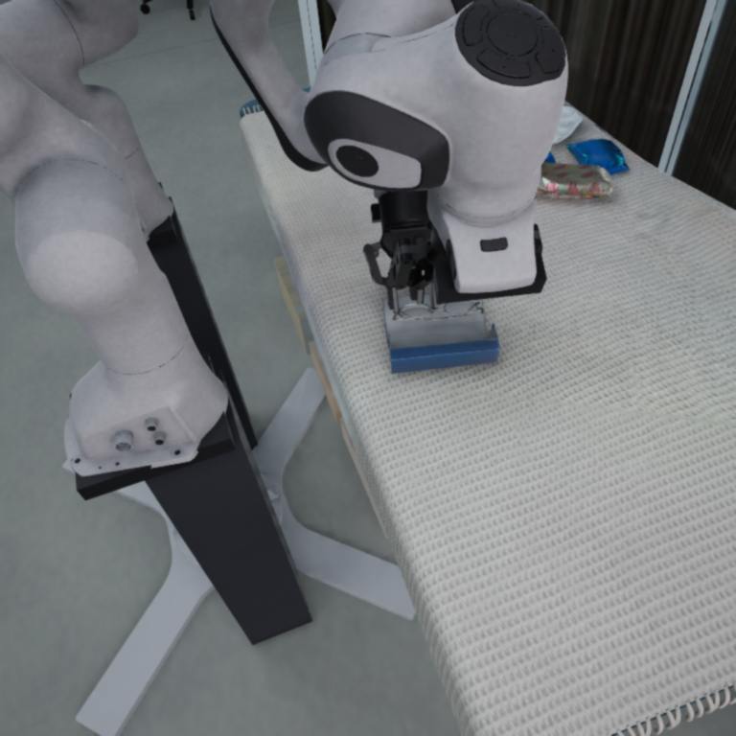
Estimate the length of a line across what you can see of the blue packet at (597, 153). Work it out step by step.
True span ≈ 11.9 cm
Edges: (570, 143), (625, 163)
Span in the image = √((625 - 570)² + (163 - 143)²) = 59 px
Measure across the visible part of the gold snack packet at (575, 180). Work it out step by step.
True span ≈ 6.5 cm
Edges: (574, 197), (576, 164)
Span in the image = √((576 - 574)² + (197 - 164)²) = 33 px
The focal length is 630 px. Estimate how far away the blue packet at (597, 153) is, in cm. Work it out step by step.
Distance from the camera = focal length · true span / span in the image = 630 · 11.9 / 59 = 127.1 cm
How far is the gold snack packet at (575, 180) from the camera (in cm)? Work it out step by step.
Distance from the camera = focal length · true span / span in the image = 630 · 6.5 / 33 = 124.1 cm
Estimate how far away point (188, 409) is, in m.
0.81
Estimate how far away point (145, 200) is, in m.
1.13
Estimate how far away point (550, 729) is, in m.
0.62
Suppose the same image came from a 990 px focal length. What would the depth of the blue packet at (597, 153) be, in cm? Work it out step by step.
Distance from the camera = focal length · true span / span in the image = 990 · 11.9 / 59 = 199.7 cm
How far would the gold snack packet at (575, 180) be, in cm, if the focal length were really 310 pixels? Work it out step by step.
Distance from the camera = focal length · true span / span in the image = 310 · 6.5 / 33 = 61.1 cm
